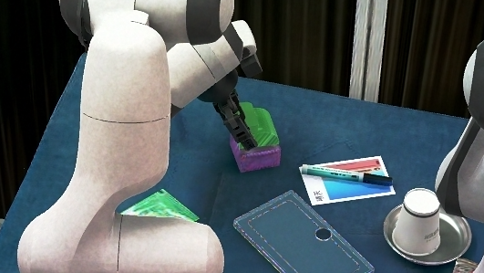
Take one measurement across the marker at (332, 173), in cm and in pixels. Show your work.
Actual size ~ 9.9 cm
Opposite edges: (301, 169), (363, 177)
Apparent size = sqrt((363 - 301)**2 + (177 - 169)**2) = 63 px
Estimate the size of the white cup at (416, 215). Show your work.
Actual size ~ 10.4 cm
Opposite edges: (416, 188), (416, 255)
Apparent size = 255 - 188 = 67 px
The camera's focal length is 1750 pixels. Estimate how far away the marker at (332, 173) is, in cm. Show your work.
Depth = focal length * actual size / apparent size = 1750 * 9.9 / 63 = 275.0 cm
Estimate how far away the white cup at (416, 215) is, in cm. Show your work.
Depth = focal length * actual size / apparent size = 1750 * 10.4 / 67 = 271.6 cm
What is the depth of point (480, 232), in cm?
273.5
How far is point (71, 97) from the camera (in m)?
2.939
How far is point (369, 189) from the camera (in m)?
2.796
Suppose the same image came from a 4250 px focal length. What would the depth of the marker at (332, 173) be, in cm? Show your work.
Depth = focal length * actual size / apparent size = 4250 * 9.9 / 63 = 667.9 cm
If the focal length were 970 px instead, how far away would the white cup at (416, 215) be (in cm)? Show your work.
Depth = focal length * actual size / apparent size = 970 * 10.4 / 67 = 150.6 cm
